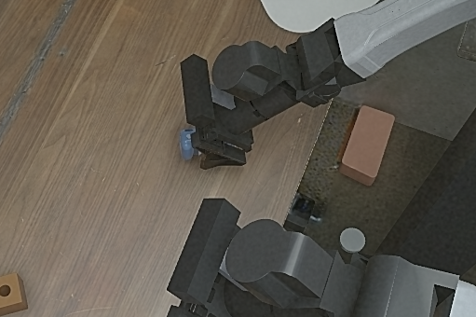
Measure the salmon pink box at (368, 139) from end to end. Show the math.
Physical size ≈ 21.6 cm
Edge pixels: (354, 179), (379, 110)
Size in pixels = √((379 - 354)² + (179 - 110)²) = 73 px
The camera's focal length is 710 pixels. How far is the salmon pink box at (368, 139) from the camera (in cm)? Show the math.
Distance from the camera = focal length × physical size / size in pixels = 710 × 21.6 / 73 = 210.1 cm
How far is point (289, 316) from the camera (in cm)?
60.3
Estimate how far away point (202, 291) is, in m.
0.591
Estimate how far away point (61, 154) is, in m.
1.107
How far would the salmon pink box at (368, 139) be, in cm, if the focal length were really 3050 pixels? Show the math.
Distance from the camera = focal length × physical size / size in pixels = 3050 × 21.6 / 73 = 902.5 cm
